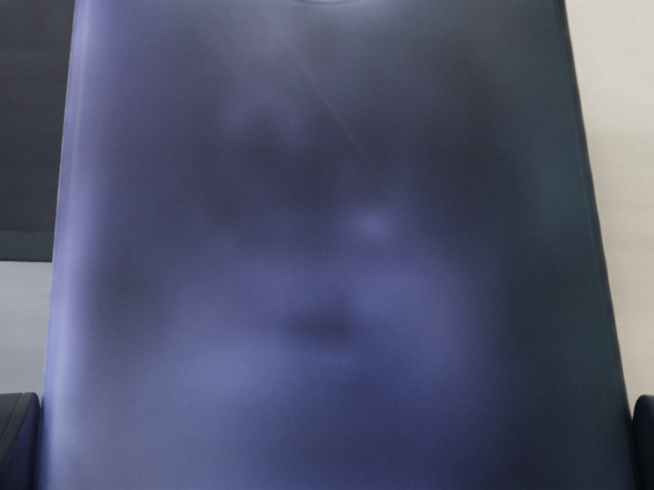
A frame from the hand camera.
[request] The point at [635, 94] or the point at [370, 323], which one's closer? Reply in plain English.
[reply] The point at [370, 323] is closest.
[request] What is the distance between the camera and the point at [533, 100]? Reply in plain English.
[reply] It's about 16.1 centimeters away.
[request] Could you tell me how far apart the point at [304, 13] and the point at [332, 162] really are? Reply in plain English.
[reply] They're about 2.8 centimeters apart.
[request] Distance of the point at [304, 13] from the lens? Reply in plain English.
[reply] Somewhere near 16.5 centimeters.
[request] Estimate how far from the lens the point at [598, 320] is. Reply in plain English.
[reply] I'd say 14.7 centimeters.
